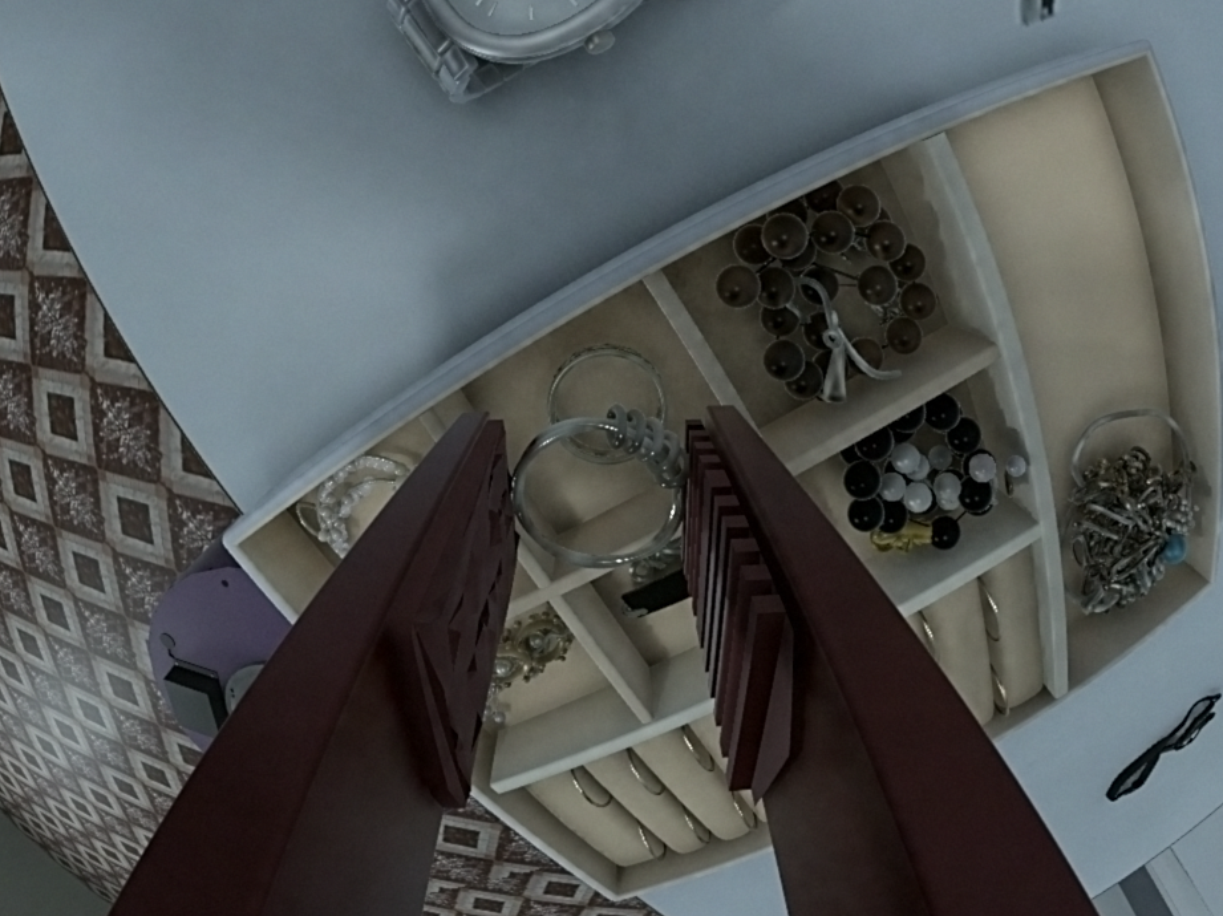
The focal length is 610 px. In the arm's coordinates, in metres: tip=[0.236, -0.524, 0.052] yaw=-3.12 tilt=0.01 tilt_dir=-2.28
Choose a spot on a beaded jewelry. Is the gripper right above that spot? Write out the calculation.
Beaded jewelry: pixel (962, 490)
Spot straight below the gripper: (599, 407)
Gap right in the image: about 0.071 m
Gap up in the image: about -0.013 m
Image right, in the arm's axes = (cos(yaw), sin(yaw)) = (cos(-3.12), sin(-3.12)) = (-1.000, -0.022)
Image up, in the arm's axes = (-sin(yaw), cos(yaw)) = (0.022, -1.000)
Move = gap right * image right + gap up * image up = 0.071 * (-1.000, -0.022) + (-0.013) * (0.022, -1.000) = (-0.071, 0.011) m
New position = tip + move = (0.236, -0.524) + (-0.071, 0.011) = (0.165, -0.513) m
Distance to move = sqrt((-0.071)^2 + 0.011^2) = 0.072 m
Lined up (within 0.02 m)? 0.072 >= 0.02, so no
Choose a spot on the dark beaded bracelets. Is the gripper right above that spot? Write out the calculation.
Dark beaded bracelets: pixel (907, 263)
Spot straight below the gripper: (599, 407)
Gap right in the image: about 0.056 m
Gap up in the image: about 0.030 m
Image right, in the arm's axes = (cos(yaw), sin(yaw)) = (cos(-3.12), sin(-3.12)) = (-1.000, -0.022)
Image up, in the arm's axes = (-sin(yaw), cos(yaw)) = (0.022, -1.000)
Move = gap right * image right + gap up * image up = 0.056 * (-1.000, -0.022) + 0.030 * (0.022, -1.000) = (-0.055, -0.031) m
New position = tip + move = (0.236, -0.524) + (-0.055, -0.031) = (0.181, -0.555) m
Distance to move = sqrt((-0.055)^2 + (-0.031)^2) = 0.063 m
Lined up (within 0.02 m)? 0.063 >= 0.02, so no
